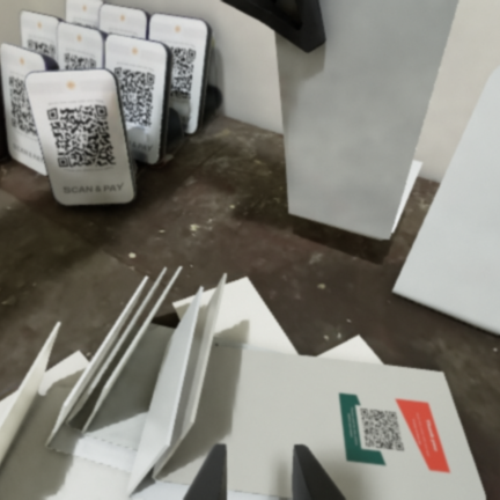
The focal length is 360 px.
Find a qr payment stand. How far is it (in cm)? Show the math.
Pixel: (73, 154)
Opposite edges: (68, 69), (96, 205)
Size in the image = √((96 − 68)² + (205 − 69)²) = 139 px
Actual size ≈ 15.1 cm
Distance from the camera = focal length × actual size / size in the image = 360 × 15.1 / 139 = 39.1 cm
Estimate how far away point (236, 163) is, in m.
0.505
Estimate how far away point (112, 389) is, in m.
0.276
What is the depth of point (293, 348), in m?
0.314
